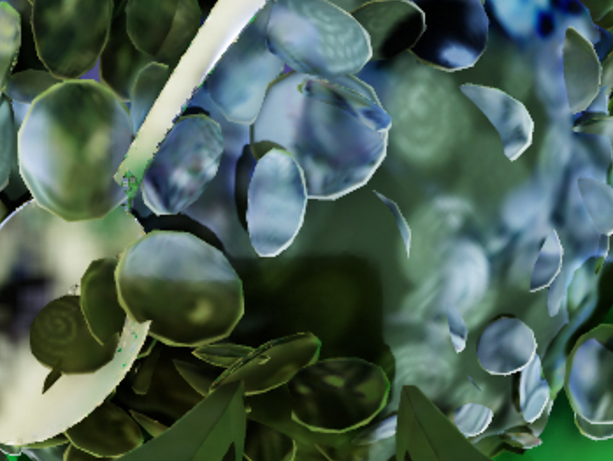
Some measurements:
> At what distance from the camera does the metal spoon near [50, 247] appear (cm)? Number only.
10.2
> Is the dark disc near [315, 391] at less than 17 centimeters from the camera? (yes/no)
yes
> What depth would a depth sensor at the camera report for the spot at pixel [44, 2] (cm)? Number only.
8.3
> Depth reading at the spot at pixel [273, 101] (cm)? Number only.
9.6
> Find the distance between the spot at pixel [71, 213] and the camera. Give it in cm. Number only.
9.2
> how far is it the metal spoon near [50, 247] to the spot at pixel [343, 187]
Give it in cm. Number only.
6.2
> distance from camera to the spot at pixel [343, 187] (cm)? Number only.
10.2
